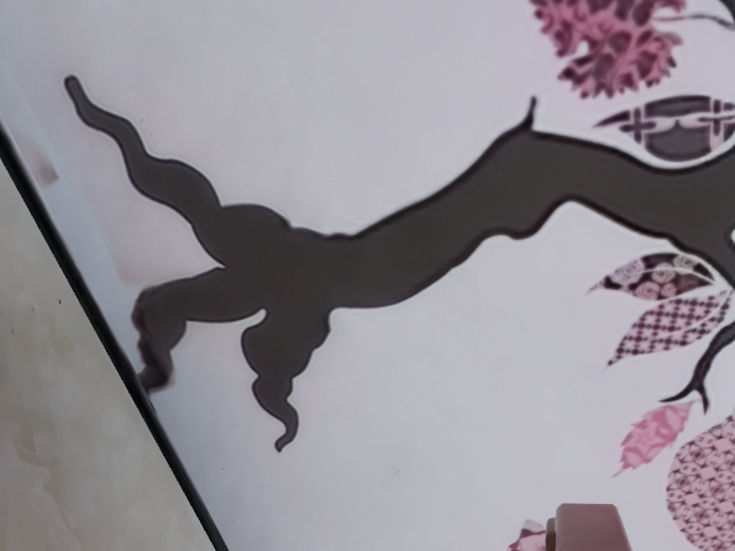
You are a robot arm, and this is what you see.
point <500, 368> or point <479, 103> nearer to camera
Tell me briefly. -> In the depth comparison of point <500, 368> and point <479, 103>, the closer one is point <479, 103>.
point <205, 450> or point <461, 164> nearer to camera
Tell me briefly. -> In the depth comparison of point <205, 450> and point <461, 164>, the closer one is point <461, 164>.
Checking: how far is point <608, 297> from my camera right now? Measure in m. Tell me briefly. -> The z-distance from the camera to point <608, 297> is 0.514 m.
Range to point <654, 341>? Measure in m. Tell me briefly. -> In camera coordinates, point <654, 341> has a depth of 0.525 m.
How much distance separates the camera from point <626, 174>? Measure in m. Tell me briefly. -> Seen from the camera, point <626, 174> lies at a depth of 0.475 m.
